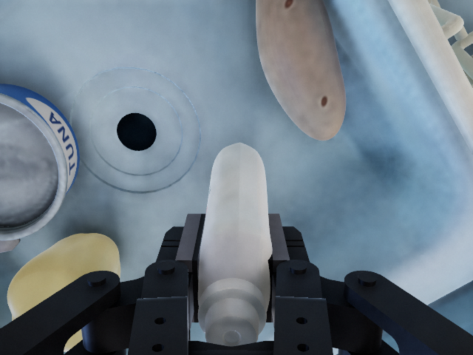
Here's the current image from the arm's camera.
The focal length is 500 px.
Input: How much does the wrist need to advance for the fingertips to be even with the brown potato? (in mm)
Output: 25
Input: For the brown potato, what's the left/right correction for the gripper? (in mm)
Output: right: 28
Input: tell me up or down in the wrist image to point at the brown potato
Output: up
